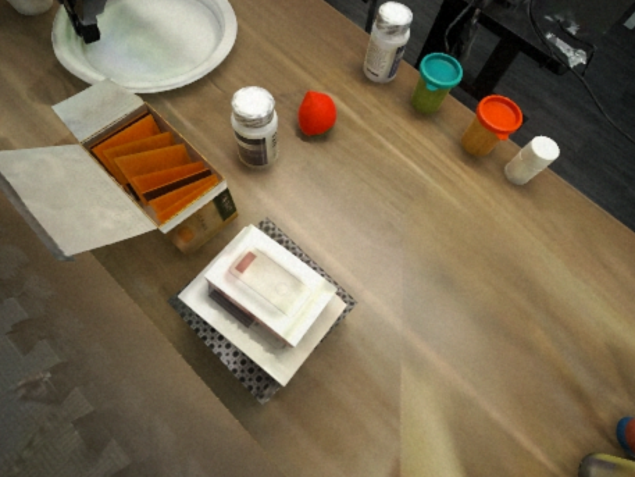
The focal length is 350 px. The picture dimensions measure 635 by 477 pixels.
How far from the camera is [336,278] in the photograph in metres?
0.362

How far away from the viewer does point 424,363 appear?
0.337 meters

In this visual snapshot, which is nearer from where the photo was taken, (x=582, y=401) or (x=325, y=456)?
(x=325, y=456)

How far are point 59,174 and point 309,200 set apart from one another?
223 millimetres

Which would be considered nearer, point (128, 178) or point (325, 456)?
point (325, 456)

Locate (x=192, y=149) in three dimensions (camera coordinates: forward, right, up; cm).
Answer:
(32.1, -11.3, 8.1)

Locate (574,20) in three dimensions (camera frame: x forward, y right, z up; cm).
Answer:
(65.3, 49.4, 41.9)

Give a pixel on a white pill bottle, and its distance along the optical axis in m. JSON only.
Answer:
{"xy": [263, 141], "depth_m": 0.356}

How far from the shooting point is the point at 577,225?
16.02 inches

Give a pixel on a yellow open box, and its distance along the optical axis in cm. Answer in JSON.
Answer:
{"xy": [49, 184], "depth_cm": 26.4}

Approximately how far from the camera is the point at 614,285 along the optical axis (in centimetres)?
38.2

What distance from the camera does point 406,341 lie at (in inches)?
13.53

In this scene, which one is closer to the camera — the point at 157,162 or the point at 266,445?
the point at 266,445

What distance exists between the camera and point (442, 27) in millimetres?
879

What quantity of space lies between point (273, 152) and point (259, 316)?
0.225 meters

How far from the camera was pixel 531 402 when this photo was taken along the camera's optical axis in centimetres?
33.1

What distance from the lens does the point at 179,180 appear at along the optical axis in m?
0.308

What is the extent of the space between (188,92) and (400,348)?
1.266 ft

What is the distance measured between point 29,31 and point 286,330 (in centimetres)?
52.5
